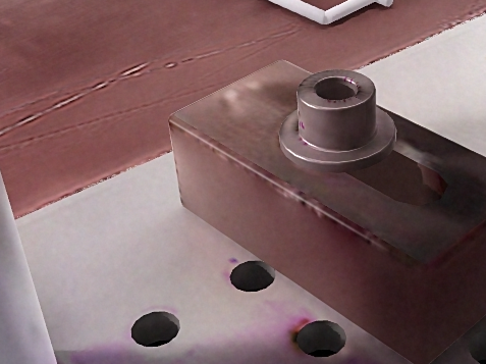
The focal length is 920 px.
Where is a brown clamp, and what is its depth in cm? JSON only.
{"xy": [357, 197], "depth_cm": 18.6}
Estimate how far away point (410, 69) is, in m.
0.281
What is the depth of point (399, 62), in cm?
28.4
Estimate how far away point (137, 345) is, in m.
0.191
